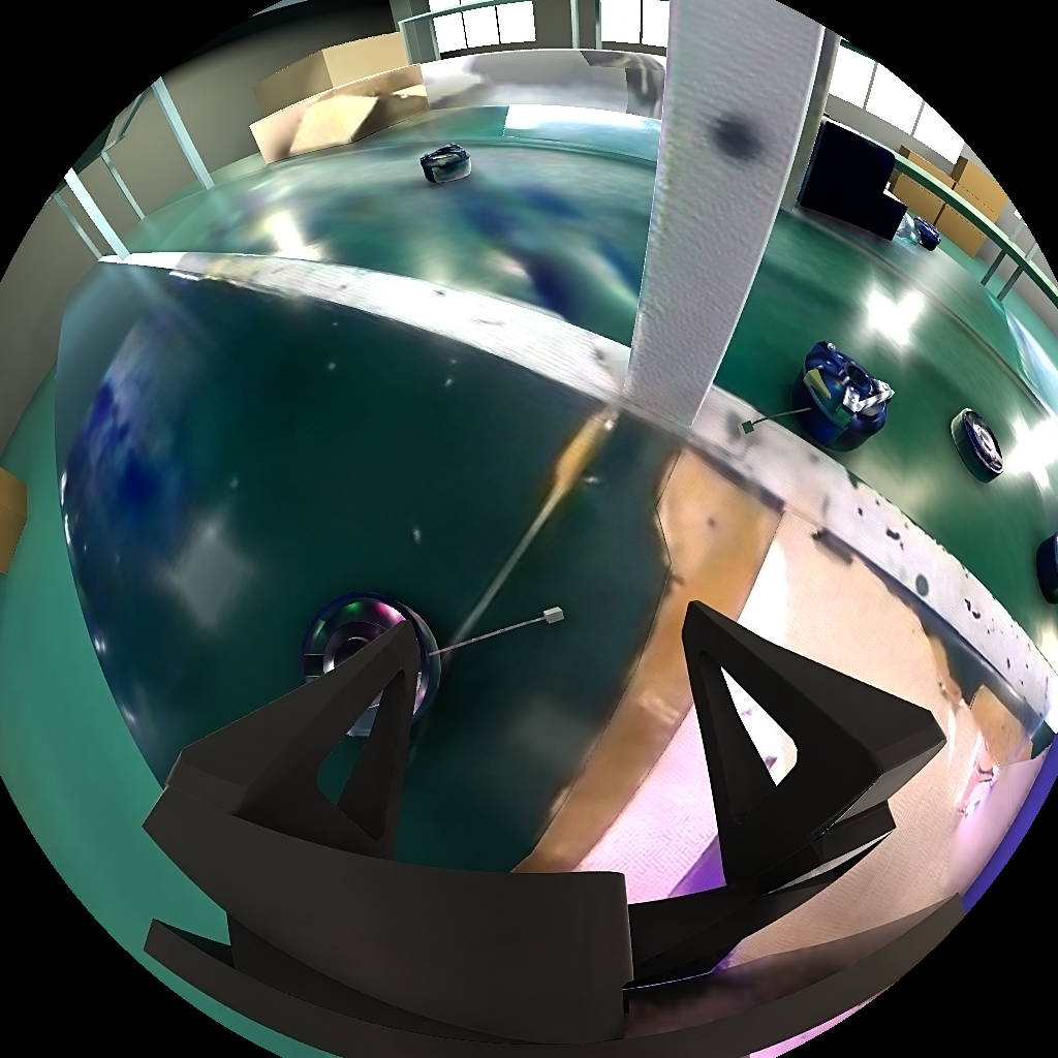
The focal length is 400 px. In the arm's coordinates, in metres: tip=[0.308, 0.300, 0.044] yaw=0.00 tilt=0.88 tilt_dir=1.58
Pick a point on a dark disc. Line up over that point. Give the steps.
Dark disc: pixel (970, 447)
Where the gripper would land: (552, 646)
Gap right in the image: about 0.350 m
Gap up in the image: about 0.102 m
Image right, in the arm's axes = (cos(yaw), sin(yaw)) = (cos(0.00), sin(0.00)) = (1.000, 0.000)
Image up, in the arm's axes = (-sin(yaw), cos(yaw)) = (0.000, 1.000)
Move = gap right * image right + gap up * image up = 0.350 * (1.000, 0.000) + 0.102 * (0.000, 1.000) = (0.350, 0.102) m
Goal = tip + move = (0.308, 0.300) + (0.350, 0.102) = (0.658, 0.402) m
Distance to move = sqrt(0.350^2 + 0.102^2) = 0.365 m
Already lined up (within 0.02 m)? 0.365 >= 0.02, so no
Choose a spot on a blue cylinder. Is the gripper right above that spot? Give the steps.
Blue cylinder: pixel (826, 401)
Where the gripper would land: (552, 646)
Gap right in the image: about 0.160 m
Gap up in the image: about 0.111 m
Image right, in the arm's axes = (cos(yaw), sin(yaw)) = (cos(0.00), sin(0.00)) = (1.000, 0.000)
Image up, in the arm's axes = (-sin(yaw), cos(yaw)) = (0.000, 1.000)
Move = gap right * image right + gap up * image up = 0.160 * (1.000, 0.000) + 0.111 * (0.000, 1.000) = (0.160, 0.111) m
Goal = tip + move = (0.308, 0.300) + (0.160, 0.111) = (0.468, 0.411) m
Distance to move = sqrt(0.160^2 + 0.111^2) = 0.195 m
Lined up (within 0.02 m)? 0.195 >= 0.02, so no
